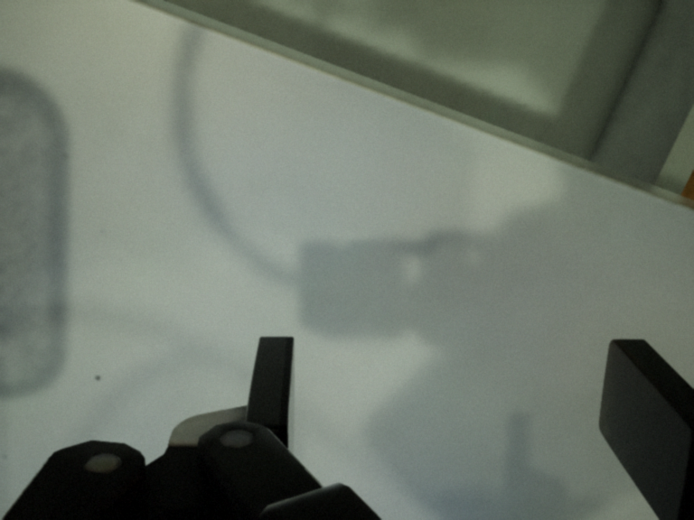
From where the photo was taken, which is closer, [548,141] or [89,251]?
[89,251]

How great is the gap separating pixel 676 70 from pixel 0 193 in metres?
0.26

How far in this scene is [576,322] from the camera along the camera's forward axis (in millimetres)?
249

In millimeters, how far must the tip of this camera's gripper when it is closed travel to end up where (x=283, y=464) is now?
68

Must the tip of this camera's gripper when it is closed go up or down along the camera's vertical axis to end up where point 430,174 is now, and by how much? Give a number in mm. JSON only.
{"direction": "up", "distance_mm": 49}

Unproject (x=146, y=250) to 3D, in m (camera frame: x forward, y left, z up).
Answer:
(0.237, 0.060, 0.003)

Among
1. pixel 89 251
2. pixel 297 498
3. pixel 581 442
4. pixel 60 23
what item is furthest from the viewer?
pixel 581 442

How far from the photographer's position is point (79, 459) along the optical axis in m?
0.11

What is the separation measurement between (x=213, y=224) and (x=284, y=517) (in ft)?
0.50

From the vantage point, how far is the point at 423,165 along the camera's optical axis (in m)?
0.23

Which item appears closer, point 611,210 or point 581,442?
point 611,210

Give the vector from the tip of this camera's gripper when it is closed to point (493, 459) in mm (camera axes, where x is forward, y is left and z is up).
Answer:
(95, -28, -44)

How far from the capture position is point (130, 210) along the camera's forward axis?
0.765 ft

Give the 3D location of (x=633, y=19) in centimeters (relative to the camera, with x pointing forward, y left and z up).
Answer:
(35.6, -12.9, 10.9)

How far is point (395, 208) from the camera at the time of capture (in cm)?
23.5

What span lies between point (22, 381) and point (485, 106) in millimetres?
232

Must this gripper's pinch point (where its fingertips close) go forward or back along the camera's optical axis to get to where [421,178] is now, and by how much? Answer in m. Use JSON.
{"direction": "forward", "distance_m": 0.063}

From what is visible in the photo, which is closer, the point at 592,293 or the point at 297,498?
the point at 297,498

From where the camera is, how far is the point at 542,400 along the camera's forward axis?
0.26 metres

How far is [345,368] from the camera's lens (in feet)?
0.83

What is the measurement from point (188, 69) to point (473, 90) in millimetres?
178

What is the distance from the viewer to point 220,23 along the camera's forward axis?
240 mm

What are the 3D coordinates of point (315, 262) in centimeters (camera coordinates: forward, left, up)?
(24.0, 1.0, -0.1)

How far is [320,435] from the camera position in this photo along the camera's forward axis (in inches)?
10.22

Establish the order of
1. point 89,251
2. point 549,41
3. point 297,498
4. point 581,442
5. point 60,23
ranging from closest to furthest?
1. point 297,498
2. point 60,23
3. point 89,251
4. point 581,442
5. point 549,41

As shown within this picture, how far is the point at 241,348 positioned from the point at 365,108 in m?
0.08

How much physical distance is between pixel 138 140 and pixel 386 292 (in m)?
0.09
